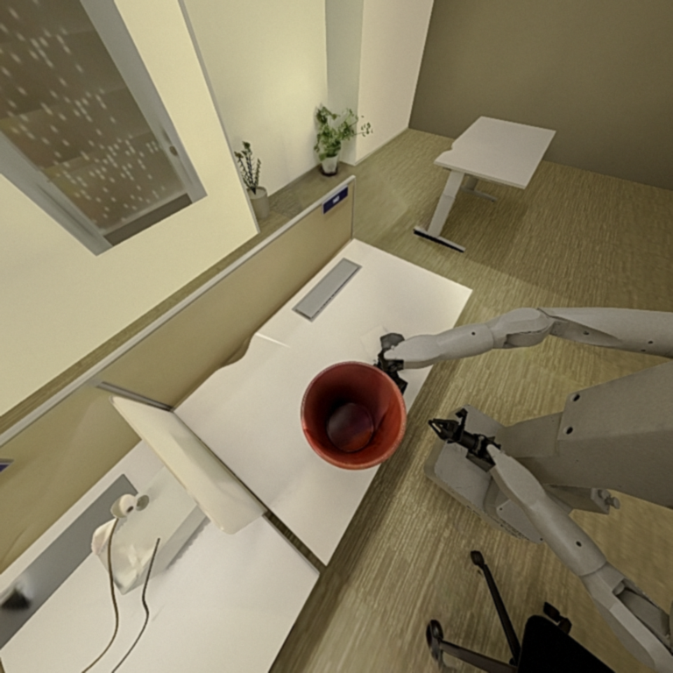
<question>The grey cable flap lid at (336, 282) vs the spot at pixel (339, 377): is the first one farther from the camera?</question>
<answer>Yes</answer>
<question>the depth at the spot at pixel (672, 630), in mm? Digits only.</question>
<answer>452</answer>
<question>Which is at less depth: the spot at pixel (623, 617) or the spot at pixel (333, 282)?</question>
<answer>spot at pixel (623, 617)</answer>
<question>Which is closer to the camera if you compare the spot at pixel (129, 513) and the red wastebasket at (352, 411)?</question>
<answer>spot at pixel (129, 513)</answer>
